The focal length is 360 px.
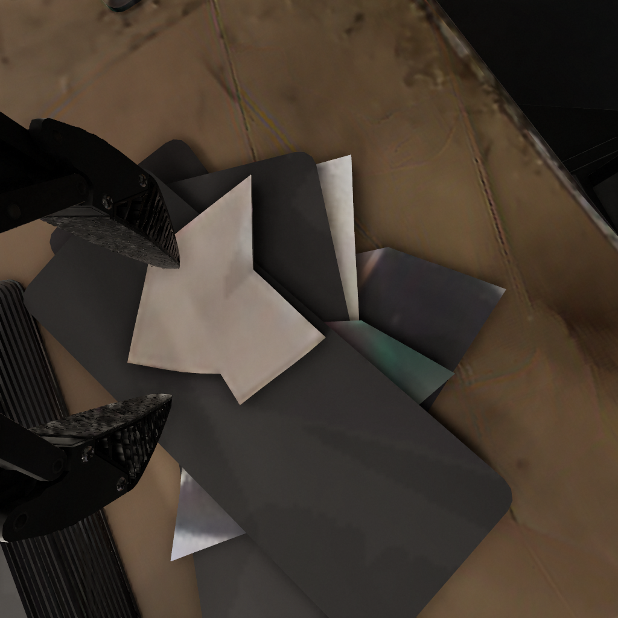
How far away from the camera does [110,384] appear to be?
0.211m

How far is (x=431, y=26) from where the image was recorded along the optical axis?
0.236 metres

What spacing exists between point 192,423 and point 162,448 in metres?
0.038

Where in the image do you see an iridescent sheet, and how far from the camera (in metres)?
(426, 371), 0.196 metres

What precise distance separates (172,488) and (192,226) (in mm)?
159

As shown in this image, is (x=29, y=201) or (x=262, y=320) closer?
(x=29, y=201)

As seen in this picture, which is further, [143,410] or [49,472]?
[143,410]

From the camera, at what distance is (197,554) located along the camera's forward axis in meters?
0.202

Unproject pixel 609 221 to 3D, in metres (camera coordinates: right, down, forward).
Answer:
(0.455, -0.132, 0.543)

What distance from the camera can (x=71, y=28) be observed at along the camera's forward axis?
258 mm

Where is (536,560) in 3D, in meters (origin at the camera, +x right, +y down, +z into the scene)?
(0.128, 0.142, 0.202)

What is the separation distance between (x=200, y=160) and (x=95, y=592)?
26.3 centimetres

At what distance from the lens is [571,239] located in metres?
0.215

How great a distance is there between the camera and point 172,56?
0.249 meters

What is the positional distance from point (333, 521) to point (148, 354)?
0.446ft

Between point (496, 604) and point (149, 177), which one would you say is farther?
point (496, 604)

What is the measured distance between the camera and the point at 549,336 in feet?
0.692

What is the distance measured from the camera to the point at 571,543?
202 mm
